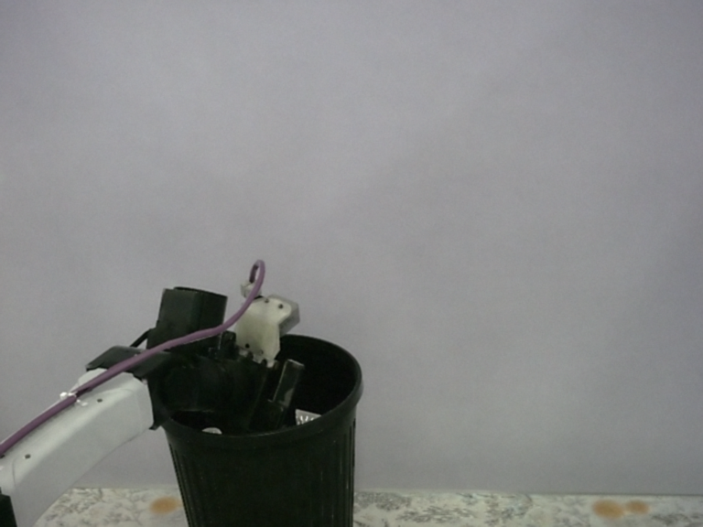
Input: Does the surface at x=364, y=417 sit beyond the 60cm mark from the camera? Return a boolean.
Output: true
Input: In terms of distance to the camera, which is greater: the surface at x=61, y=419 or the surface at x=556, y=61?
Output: the surface at x=556, y=61
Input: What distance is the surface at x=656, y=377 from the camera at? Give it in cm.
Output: 115.5cm
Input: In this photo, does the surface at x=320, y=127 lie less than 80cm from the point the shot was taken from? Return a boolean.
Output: false
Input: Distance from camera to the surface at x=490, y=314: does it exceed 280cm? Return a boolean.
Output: false
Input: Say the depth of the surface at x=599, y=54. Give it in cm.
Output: 100.7cm
